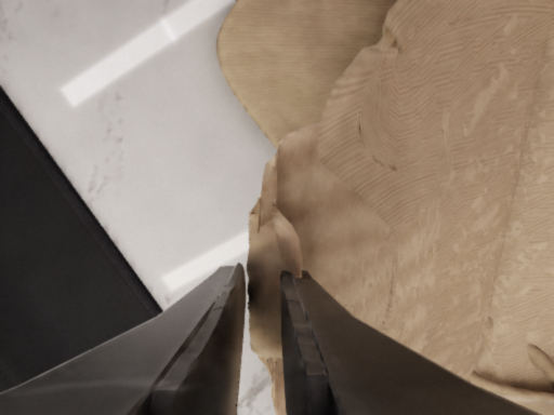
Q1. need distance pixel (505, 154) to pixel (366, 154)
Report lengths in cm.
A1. Just about 5.5 cm.

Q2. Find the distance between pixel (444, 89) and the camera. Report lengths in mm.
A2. Estimated at 113 mm.

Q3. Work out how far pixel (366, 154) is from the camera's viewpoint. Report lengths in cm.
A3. I'd estimate 10.7 cm.

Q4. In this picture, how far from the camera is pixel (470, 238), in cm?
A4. About 13.9 cm from the camera.

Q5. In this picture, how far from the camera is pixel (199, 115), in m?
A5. Roughly 0.155 m from the viewpoint.

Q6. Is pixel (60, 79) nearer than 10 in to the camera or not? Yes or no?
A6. Yes.

